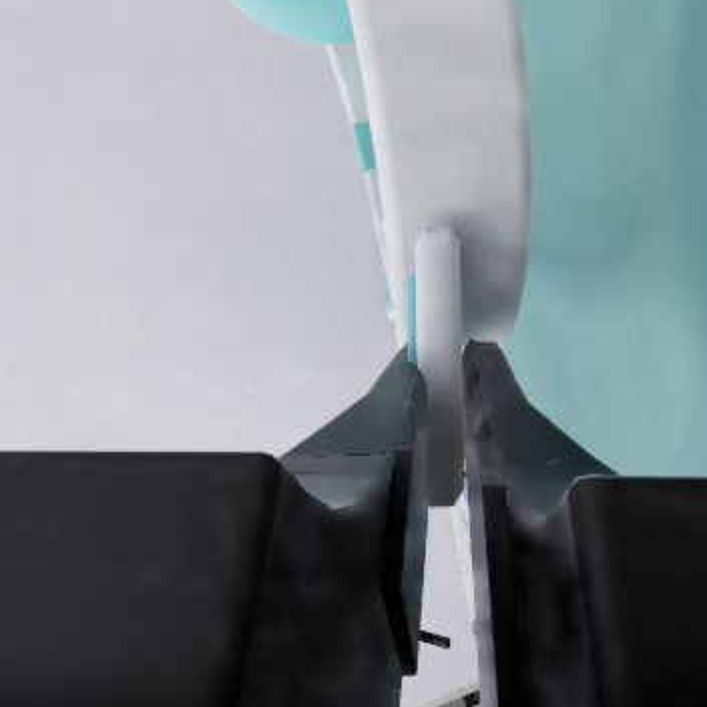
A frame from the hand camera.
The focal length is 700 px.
| point (487, 300) camera depth (centimetres) | 14.2 |
| point (448, 83) depth from viewpoint (centimetres) | 11.3 |
| point (274, 491) distance from lens (centimetres) | 3.4 |
| distance from point (274, 491) to point (448, 83) (centimetres) | 9.6 |
| point (73, 376) range from camera (centimetres) | 46.4 |
| measured distance point (438, 294) to point (125, 296) (centimetres) | 36.3 |
